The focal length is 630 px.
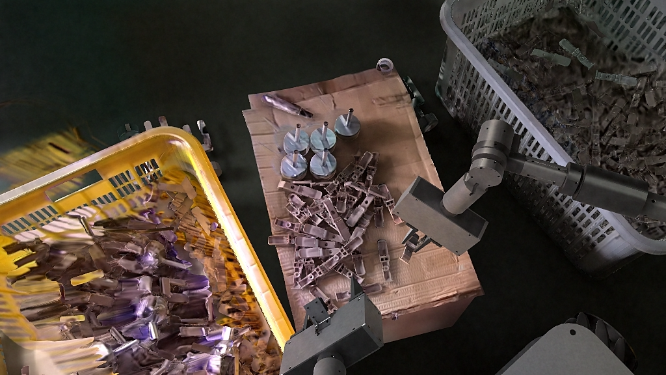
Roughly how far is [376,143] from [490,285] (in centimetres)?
52.0

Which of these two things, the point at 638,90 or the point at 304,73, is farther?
the point at 304,73

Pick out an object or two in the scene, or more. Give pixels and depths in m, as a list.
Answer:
- mauve clip [405, 258]: 1.196 m
- silver disc fitting [326, 136]: 1.457 m

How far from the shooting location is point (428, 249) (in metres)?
1.382

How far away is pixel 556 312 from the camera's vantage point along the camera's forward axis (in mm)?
1659

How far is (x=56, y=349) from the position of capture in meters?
1.282

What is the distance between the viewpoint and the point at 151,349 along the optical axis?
1385 millimetres

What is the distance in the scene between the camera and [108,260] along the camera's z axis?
1475mm

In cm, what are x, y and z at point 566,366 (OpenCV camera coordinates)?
(48.1, 36.9, 130.6)

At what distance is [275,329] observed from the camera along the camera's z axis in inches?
51.20

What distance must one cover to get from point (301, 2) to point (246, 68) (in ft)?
0.989

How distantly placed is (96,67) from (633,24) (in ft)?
5.589

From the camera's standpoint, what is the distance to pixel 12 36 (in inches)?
78.72

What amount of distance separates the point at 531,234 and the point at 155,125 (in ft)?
3.691

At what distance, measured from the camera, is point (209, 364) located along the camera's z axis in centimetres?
128.4

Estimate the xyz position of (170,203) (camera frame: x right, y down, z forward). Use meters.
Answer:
(-0.411, 0.040, 1.600)

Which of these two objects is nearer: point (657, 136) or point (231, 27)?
point (657, 136)

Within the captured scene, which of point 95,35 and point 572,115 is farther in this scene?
point 95,35
